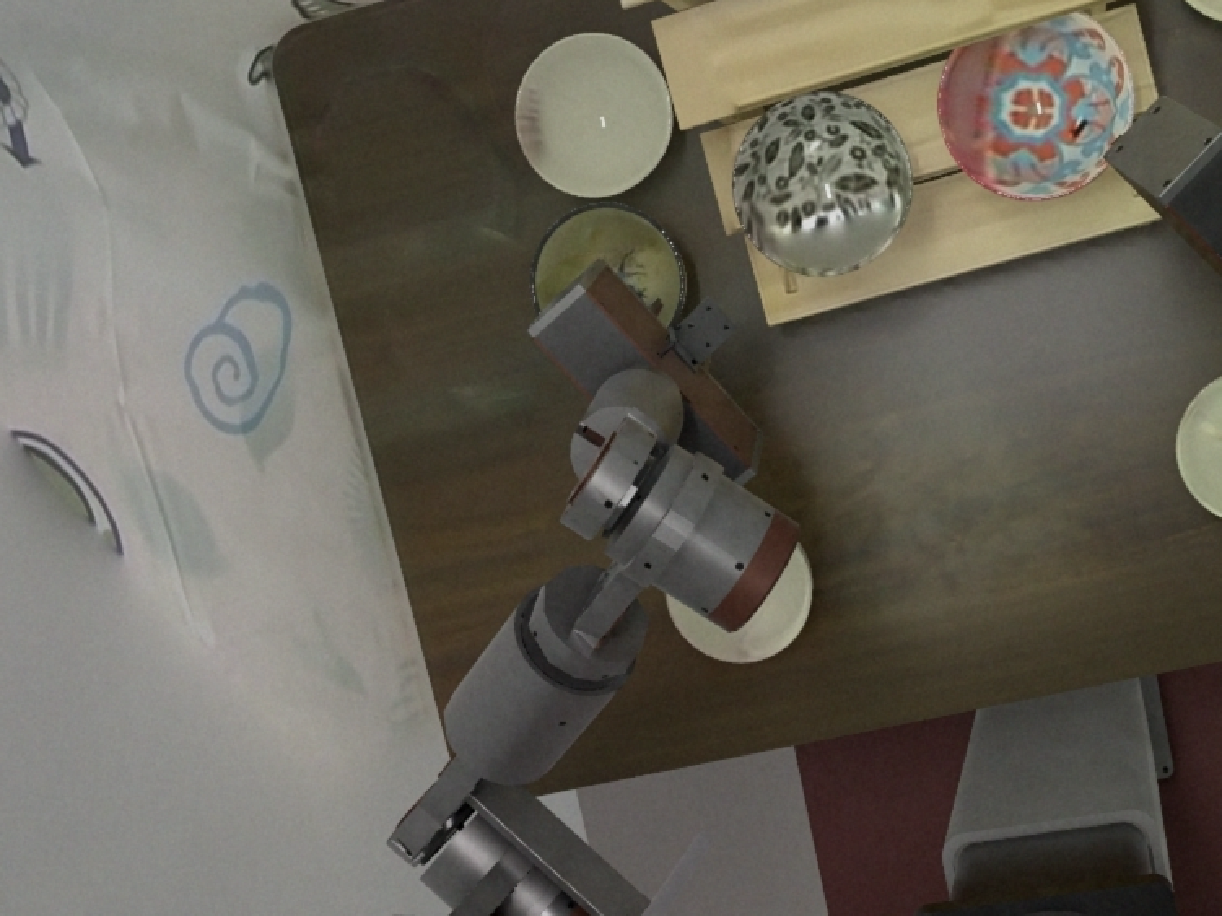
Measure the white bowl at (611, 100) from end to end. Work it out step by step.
Real size ≈ 11.1 cm
Endpoints: (536, 58), (650, 172)
Size in the image = √((650 - 536)² + (172 - 58)²) = 161 px
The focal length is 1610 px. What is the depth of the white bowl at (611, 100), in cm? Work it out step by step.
Distance = focal length × real size / size in the image = 1610 × 11.1 / 161 = 111.0 cm
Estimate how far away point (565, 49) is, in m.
1.136
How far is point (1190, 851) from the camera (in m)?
1.613
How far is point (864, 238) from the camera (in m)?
1.029
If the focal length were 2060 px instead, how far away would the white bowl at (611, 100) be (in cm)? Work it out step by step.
Distance = focal length × real size / size in the image = 2060 × 11.1 / 161 = 142.0 cm
